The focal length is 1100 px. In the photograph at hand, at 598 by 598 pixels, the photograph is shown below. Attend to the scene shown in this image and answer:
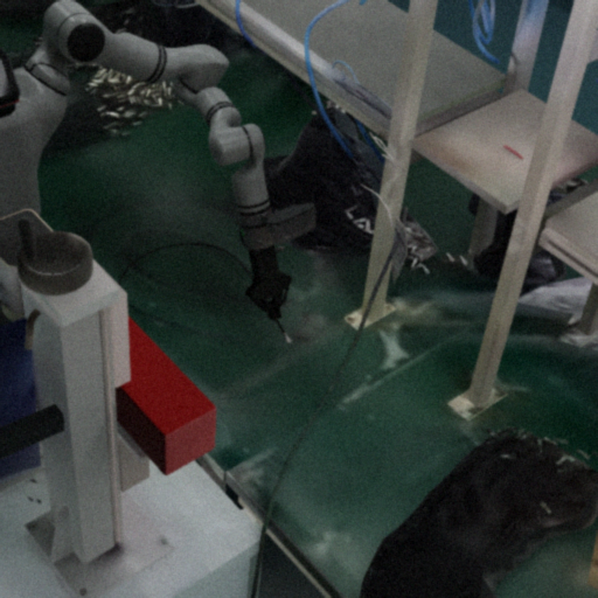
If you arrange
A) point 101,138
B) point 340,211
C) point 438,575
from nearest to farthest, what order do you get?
point 438,575
point 340,211
point 101,138

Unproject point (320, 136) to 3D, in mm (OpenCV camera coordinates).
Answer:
(42, -315, 2122)

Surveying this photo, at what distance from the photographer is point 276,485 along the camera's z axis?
71.39 inches

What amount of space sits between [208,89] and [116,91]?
72.1 cm

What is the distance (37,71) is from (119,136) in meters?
0.684

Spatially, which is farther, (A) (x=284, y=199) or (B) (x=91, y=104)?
(B) (x=91, y=104)

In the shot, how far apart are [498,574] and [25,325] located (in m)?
0.842

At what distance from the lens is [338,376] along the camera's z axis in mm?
1920

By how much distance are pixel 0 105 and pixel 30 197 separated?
0.250m

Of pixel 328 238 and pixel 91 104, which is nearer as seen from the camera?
pixel 328 238

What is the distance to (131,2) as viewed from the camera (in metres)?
2.707

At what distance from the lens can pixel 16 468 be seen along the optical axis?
1.564 meters

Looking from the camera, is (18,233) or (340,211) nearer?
(18,233)

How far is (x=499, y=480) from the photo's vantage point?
6.014 feet

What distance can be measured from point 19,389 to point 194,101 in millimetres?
711

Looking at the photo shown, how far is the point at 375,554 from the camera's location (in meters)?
1.719

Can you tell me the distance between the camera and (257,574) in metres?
1.840

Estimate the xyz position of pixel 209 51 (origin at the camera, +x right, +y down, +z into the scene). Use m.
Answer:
(-0.161, -0.445, 1.977)

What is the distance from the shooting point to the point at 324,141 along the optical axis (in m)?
2.107

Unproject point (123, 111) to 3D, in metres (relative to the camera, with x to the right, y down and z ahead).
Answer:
(-0.410, -0.437, 2.560)

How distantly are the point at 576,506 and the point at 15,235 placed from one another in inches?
39.46

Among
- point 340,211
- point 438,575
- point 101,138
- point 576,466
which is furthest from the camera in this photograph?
point 101,138

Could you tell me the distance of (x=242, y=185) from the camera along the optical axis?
6.182 ft
